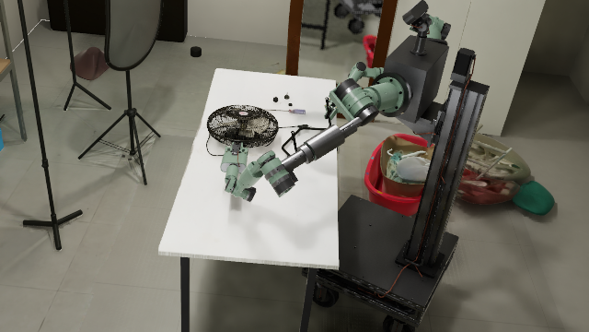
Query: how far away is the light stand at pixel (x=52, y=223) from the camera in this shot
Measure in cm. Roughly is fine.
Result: 340 cm.
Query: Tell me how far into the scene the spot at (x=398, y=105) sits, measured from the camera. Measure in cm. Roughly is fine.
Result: 235 cm.
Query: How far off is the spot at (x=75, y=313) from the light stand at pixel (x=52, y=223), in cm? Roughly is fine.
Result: 60 cm.
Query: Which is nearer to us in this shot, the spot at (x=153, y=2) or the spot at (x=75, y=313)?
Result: The spot at (x=75, y=313).
